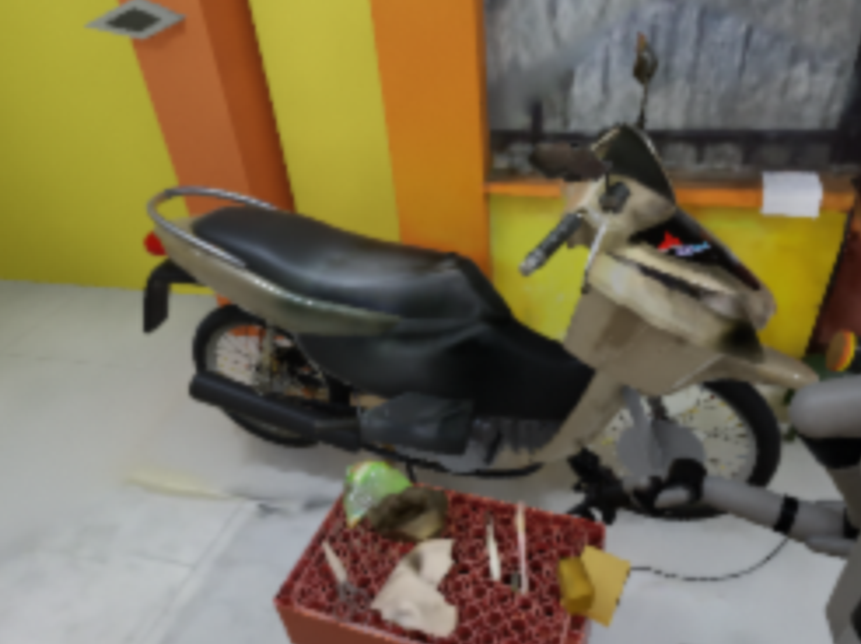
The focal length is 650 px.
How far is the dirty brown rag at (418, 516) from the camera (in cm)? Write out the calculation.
Actual size ≈ 14.1 cm
Endpoints: (367, 516), (448, 516)
Size in the image = 448 - 367 = 81 px
Distance = focal length × actual size / size in the image = 650 × 14.1 / 81 = 113.1 cm
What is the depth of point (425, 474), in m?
2.089
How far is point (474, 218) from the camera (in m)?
2.243
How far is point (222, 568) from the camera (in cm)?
185.5
